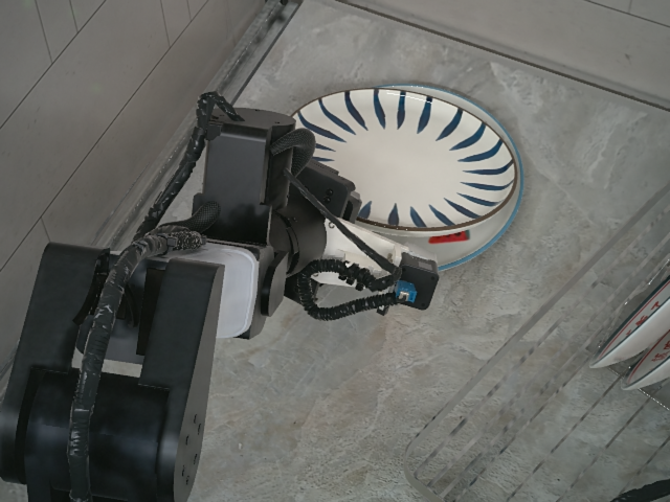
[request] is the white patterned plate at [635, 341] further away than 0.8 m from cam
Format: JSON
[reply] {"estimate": true}
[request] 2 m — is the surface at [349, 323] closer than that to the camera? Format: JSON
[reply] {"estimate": true}
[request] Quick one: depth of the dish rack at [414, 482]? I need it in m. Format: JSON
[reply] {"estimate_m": 1.08}
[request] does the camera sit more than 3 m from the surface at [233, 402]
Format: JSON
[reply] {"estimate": false}
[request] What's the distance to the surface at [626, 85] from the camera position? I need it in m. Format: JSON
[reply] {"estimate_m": 1.44}
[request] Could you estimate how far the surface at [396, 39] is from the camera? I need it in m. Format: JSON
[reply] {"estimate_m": 1.47}
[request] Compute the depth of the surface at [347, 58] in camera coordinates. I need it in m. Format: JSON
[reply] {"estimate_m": 1.46}
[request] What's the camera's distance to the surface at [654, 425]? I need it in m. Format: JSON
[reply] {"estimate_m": 1.23}
